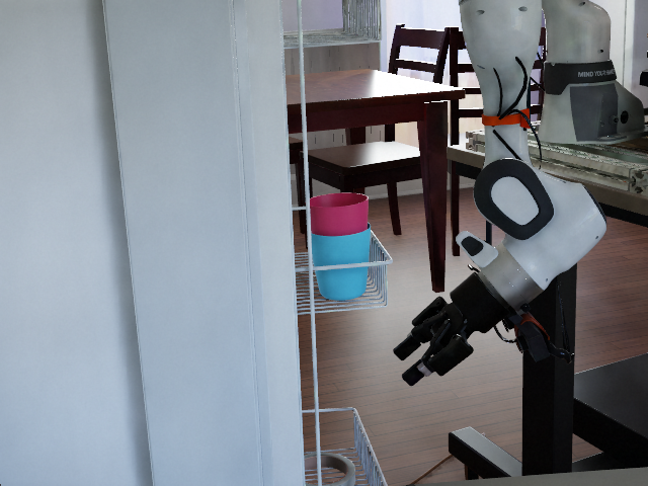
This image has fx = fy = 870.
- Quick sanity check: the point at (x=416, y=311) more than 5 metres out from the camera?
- no
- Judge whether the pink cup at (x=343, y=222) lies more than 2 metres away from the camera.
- no
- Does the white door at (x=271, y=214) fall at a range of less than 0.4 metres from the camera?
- no
